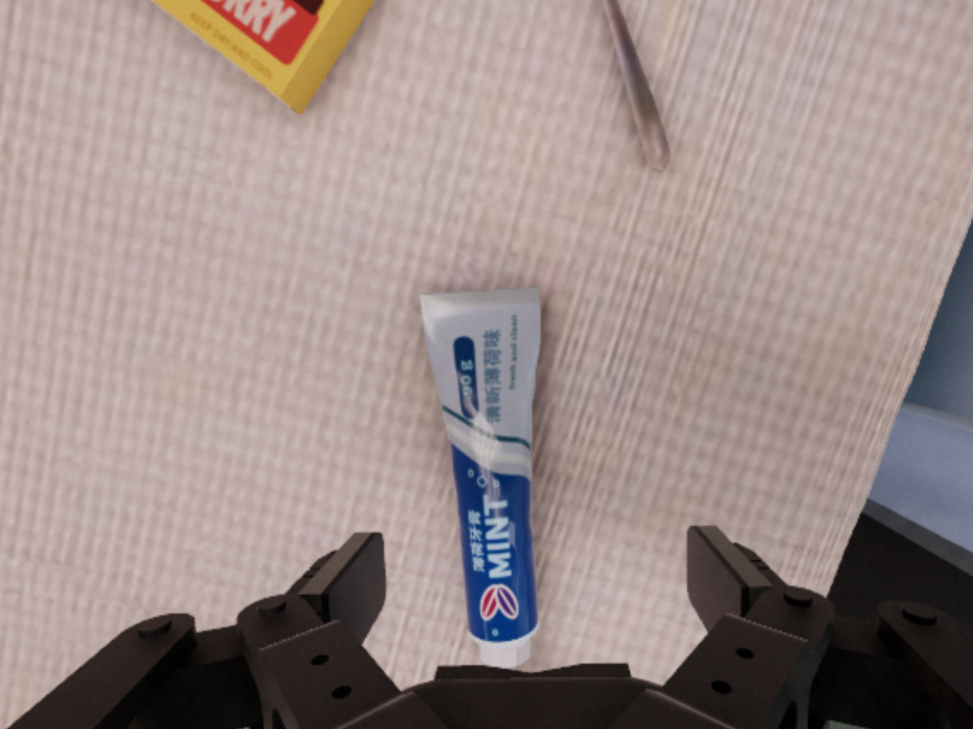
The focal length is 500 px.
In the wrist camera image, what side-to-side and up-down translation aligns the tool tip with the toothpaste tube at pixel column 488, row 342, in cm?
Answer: Left 2.2cm and up 6.1cm
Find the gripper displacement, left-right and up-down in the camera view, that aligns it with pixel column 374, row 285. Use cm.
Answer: Left 8.0cm and up 8.8cm
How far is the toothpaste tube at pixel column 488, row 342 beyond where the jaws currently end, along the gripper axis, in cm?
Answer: 8.9cm
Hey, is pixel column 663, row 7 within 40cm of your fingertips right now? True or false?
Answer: True
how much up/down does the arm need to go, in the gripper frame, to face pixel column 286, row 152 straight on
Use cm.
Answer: Up 15.1cm
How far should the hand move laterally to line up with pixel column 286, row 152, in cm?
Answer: Left 11.9cm
